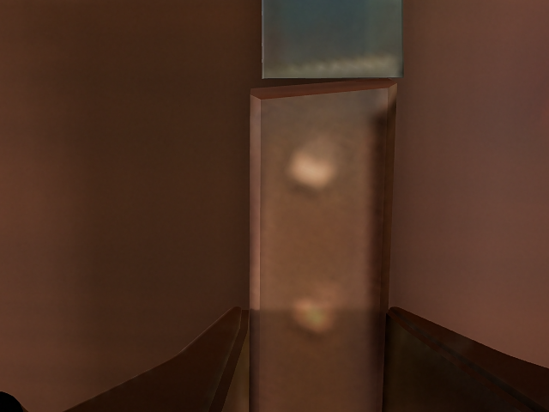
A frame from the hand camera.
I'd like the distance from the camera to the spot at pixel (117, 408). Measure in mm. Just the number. 58
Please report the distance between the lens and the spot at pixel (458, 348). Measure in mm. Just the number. 82
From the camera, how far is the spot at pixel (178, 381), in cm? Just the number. 6.6
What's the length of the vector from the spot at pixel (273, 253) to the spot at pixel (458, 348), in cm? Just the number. 3.3
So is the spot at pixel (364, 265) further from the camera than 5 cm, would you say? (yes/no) yes
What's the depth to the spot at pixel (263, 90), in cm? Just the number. 10.7
